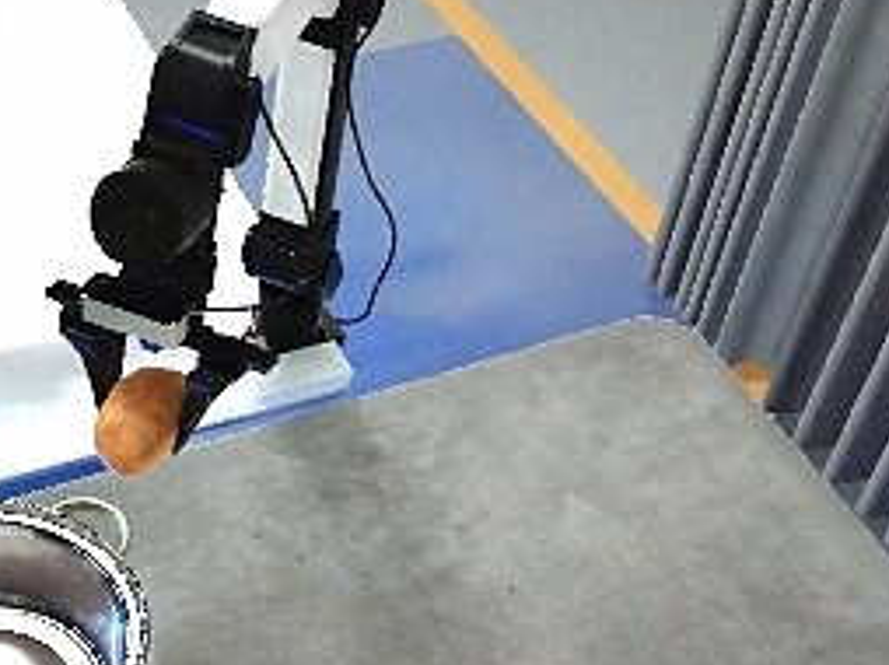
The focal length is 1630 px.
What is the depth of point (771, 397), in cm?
256.2
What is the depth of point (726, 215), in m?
2.527
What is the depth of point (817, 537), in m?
1.438
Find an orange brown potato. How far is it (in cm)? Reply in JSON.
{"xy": [134, 421], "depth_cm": 112.1}
